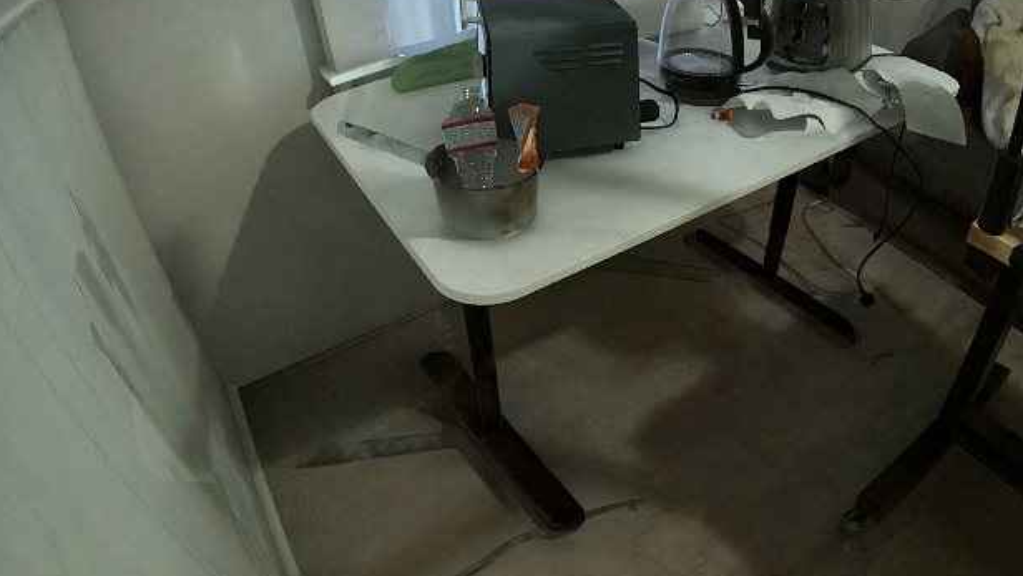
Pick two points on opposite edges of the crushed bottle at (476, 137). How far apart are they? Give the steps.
Real size ≈ 6.8 cm
Opposite edges: (443, 140), (496, 136)
Size in pixels = sqrt((496 - 443)^2 + (140 - 136)^2) = 53 px
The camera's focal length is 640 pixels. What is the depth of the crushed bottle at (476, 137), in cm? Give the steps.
Distance from the camera = focal length * real size / size in pixels = 640 * 6.8 / 53 = 82.1 cm
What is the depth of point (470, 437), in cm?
147.9
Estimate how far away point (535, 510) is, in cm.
127.6
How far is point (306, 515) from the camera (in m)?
1.33
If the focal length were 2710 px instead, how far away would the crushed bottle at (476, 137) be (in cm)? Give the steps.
Distance from the camera = focal length * real size / size in pixels = 2710 * 6.8 / 53 = 347.7 cm
